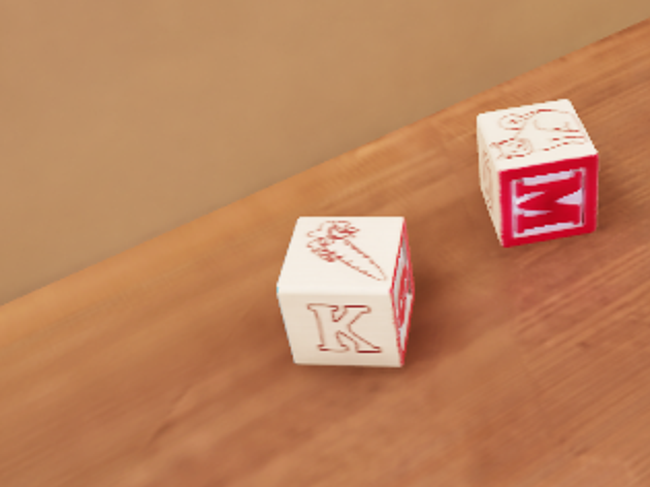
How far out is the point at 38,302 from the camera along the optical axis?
30.4 centimetres

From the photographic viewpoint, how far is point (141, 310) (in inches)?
11.58

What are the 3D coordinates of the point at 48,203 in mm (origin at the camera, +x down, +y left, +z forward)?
(-12, 83, 296)

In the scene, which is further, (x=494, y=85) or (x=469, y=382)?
(x=494, y=85)

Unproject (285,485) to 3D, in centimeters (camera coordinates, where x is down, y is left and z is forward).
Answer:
(5.9, 0.9, 23.8)

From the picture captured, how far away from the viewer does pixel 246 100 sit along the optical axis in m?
0.310

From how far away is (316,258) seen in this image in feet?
0.832

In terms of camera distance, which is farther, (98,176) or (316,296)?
(98,176)

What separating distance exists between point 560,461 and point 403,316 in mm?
56

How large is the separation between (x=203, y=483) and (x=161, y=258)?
0.297 ft

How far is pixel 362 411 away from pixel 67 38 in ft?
0.431

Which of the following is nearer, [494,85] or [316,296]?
[316,296]

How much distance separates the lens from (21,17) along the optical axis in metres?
0.263

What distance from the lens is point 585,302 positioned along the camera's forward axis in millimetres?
268

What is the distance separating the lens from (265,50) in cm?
30.4

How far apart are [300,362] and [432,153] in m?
0.102

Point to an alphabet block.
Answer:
[527, 195]

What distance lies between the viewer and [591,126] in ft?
1.081
